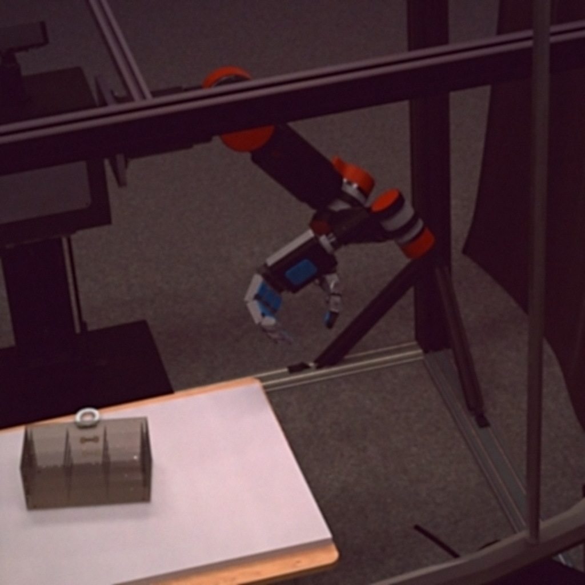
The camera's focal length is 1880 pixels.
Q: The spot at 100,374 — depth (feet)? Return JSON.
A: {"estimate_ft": 14}
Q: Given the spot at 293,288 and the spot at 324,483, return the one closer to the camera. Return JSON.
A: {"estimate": "spot at 293,288"}
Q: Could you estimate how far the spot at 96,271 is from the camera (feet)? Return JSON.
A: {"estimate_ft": 18}
